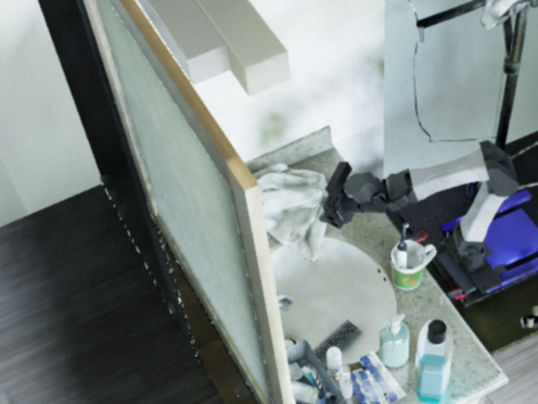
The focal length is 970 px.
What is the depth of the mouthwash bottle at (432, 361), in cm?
218.2
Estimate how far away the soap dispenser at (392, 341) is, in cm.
230.8
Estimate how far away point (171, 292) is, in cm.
319.4
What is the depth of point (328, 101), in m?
2.701
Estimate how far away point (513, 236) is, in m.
2.714
